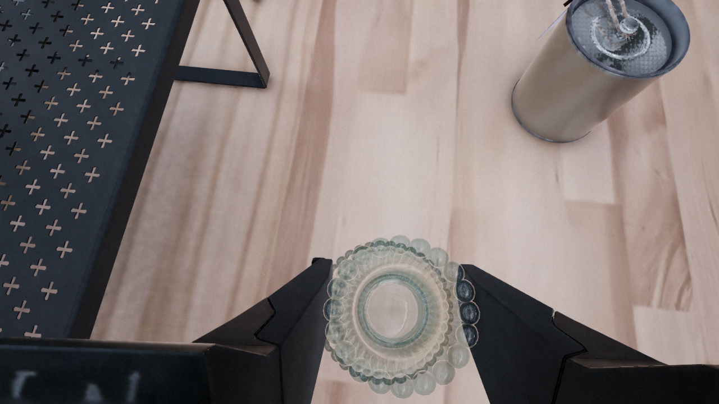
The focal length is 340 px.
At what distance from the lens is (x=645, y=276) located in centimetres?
26.2

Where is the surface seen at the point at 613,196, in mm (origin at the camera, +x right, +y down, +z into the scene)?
(211, -5, 281)

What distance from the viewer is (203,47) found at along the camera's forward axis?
0.33 meters

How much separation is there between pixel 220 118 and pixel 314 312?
0.905 ft

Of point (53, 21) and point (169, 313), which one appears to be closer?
point (53, 21)

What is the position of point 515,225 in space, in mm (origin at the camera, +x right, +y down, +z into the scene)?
(127, 19, 275)

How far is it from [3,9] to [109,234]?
13.9 cm

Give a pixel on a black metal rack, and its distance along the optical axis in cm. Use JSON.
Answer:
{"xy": [112, 200], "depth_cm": 14.1}

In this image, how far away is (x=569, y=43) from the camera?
0.726 feet

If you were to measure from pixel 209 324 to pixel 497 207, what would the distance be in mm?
245

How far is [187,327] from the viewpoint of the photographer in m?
0.26

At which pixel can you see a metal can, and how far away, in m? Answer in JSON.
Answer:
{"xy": [554, 94], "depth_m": 0.251}

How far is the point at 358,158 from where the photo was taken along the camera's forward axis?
0.29m

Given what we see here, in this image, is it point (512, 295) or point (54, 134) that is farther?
point (54, 134)

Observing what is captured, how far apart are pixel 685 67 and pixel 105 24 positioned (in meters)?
0.46

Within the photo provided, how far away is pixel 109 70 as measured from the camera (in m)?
0.16

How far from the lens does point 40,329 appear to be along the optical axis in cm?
12.6

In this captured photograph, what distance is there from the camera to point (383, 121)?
304mm
